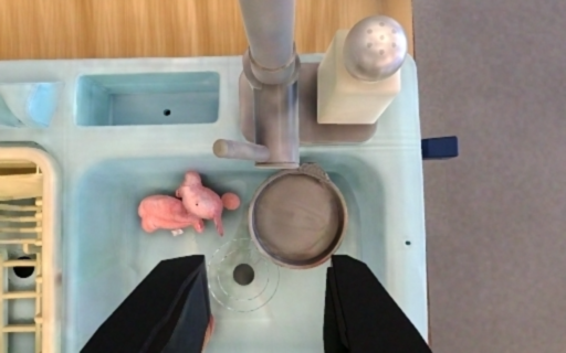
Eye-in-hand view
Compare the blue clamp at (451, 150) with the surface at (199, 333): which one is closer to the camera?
The surface at (199, 333).
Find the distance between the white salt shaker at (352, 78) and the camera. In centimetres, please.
About 14.7 cm.
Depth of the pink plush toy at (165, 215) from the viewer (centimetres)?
About 25.4 cm.
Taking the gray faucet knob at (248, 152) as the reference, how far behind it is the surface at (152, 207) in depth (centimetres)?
About 10.3 cm.
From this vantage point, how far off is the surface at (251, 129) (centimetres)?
About 20.6 cm.
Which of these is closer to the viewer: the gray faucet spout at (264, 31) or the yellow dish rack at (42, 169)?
The gray faucet spout.
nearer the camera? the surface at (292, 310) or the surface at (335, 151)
The surface at (335, 151).
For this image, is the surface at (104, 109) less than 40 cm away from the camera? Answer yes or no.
Yes.
